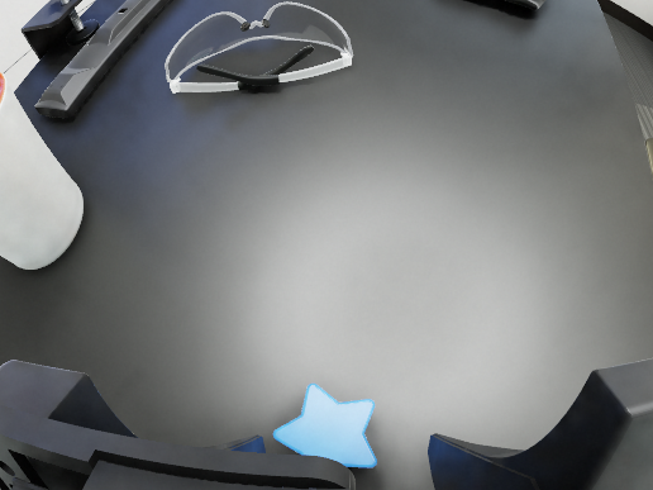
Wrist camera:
Prompt: What's the range from the camera to the clear safety glasses seen at (319, 25) (cm)? Answer in a sentence.
Response: The picture puts the clear safety glasses seen at (319, 25) at a depth of 29.2 cm.

Prompt: Check whether the blue block seen at (338, 428) lies at a greater depth than the black clamp seen at (43, 20). (Y/N)
Response: N.

Prompt: How much further from the lens than the white mug seen at (33, 210) is the remote control seen at (62, 103) (cm)? Answer in a sentence.
Response: Depth-wise, the remote control seen at (62, 103) exceeds the white mug seen at (33, 210) by 8.4 cm.

Prompt: How far is the point at (306, 420) from where the picture was taken (cm)? Answer in a sentence.
Response: The range from the camera to the point at (306, 420) is 15.3 cm.

Prompt: From the viewpoint of this shot, is the point at (547, 115) under 12 cm away? (Y/N)
Response: N.

Prompt: Is the point at (623, 351) farther from the camera than the point at (3, 86), or is it the other way around? Answer in a sentence.
Response: Checking the point at (623, 351) against the point at (3, 86), the farther from the camera turns out to be the point at (623, 351).

Prompt: How far does the point at (187, 13) lie from the point of view of this shot (cm)? Answer in a sentence.
Response: The camera sees the point at (187, 13) at a depth of 34.4 cm.

Prompt: Depth-wise, which is further back, the point at (478, 310) or the point at (9, 39)? Answer in a sentence.
Response: In terms of distance to the camera, between the point at (478, 310) and the point at (9, 39) the larger belongs to the point at (9, 39).

